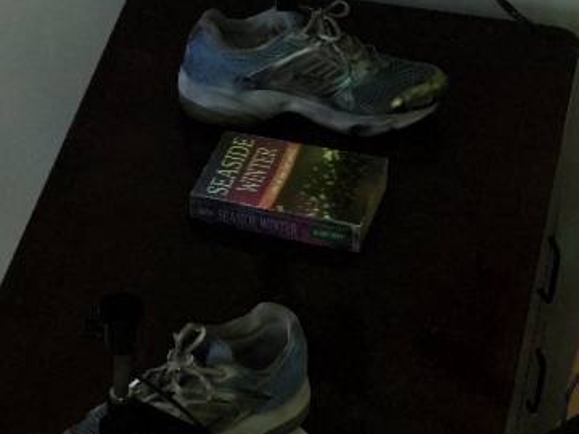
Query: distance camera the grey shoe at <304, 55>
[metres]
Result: It's 2.71 m away.
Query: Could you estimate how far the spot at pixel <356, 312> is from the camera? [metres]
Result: I'd say 2.54 m.
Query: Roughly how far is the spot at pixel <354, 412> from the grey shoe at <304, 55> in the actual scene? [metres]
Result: Straight line: 0.43 m.
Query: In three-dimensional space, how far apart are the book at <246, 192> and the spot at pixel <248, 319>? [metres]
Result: approx 0.28 m
